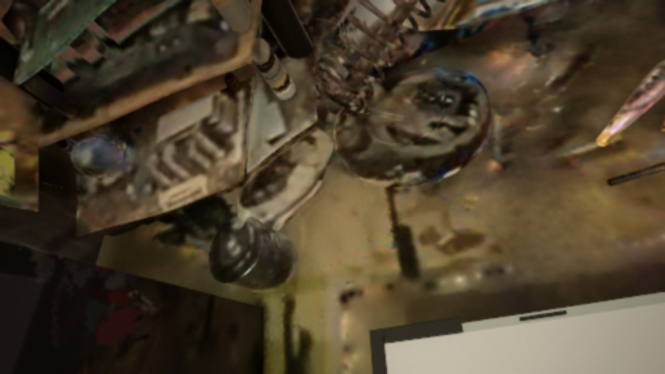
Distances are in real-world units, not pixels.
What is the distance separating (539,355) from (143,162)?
21.6 centimetres

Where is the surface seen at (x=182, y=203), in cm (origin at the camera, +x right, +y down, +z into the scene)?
(-8.0, 0.9, 19.0)

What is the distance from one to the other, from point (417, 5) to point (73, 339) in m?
0.266

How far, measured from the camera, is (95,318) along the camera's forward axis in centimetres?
14.4

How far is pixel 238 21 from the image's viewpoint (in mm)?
173

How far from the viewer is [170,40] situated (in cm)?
18.9

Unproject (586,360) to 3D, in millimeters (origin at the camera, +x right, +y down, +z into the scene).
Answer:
(87, 60, 122)

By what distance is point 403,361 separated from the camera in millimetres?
144

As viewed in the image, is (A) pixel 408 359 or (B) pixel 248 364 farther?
(B) pixel 248 364

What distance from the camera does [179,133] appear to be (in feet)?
0.655

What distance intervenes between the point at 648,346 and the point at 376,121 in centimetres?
18.4

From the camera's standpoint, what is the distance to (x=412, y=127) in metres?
0.239

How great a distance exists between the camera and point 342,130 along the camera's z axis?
0.259 m

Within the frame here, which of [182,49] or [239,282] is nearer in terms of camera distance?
[182,49]

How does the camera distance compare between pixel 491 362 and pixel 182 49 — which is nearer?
pixel 491 362

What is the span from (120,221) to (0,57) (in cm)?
9.8

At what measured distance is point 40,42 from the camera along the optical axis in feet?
0.566

